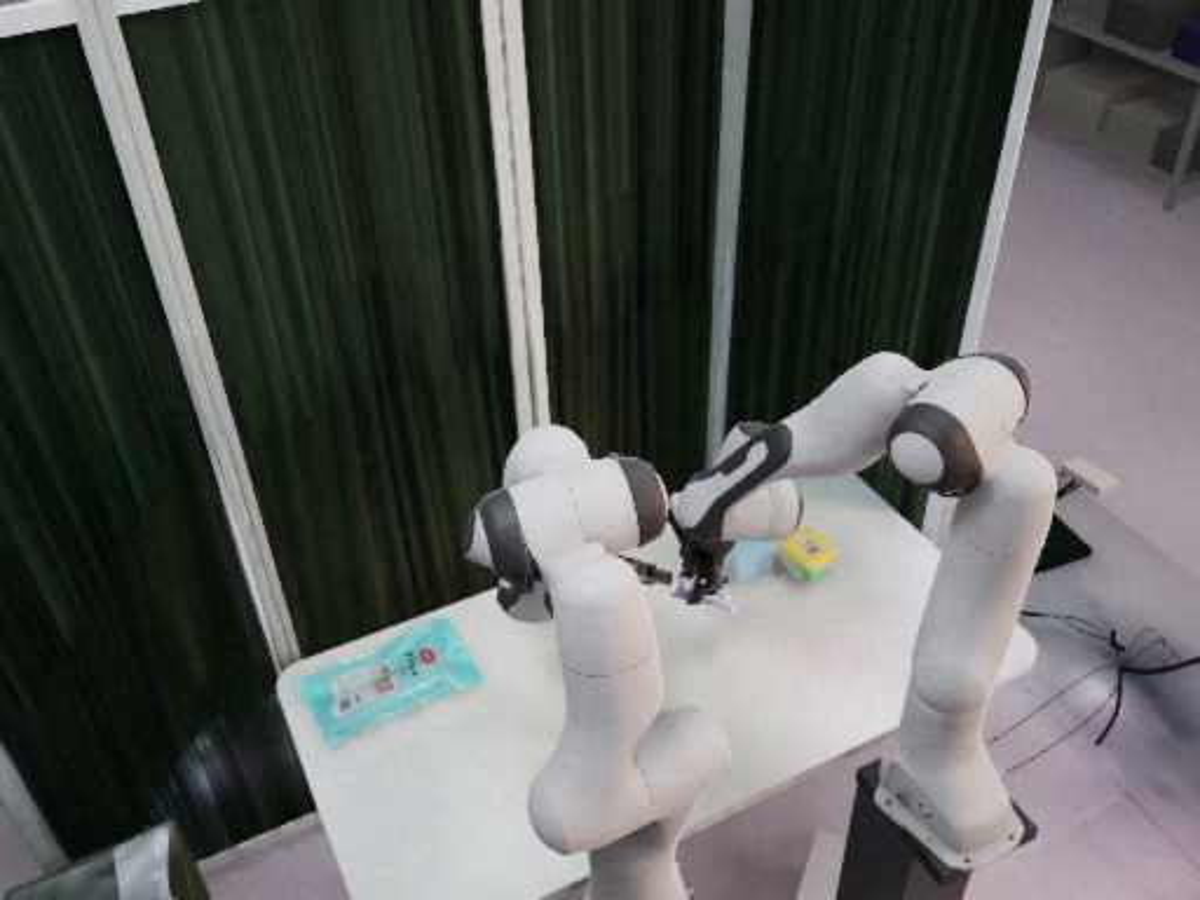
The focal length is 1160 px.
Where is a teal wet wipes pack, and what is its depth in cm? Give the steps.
Position in the image: (423, 655)
Endpoints: (311, 714), (465, 645)
Size in pixels = √((465 - 311)² + (714 - 645)²) = 169 px
Real size ≈ 27.8 cm
Depth = focal length · real size / size in pixels = 1160 · 27.8 / 169 = 190.8 cm
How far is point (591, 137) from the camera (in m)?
1.90
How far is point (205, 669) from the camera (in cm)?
210.5
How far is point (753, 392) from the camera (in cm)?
244.2
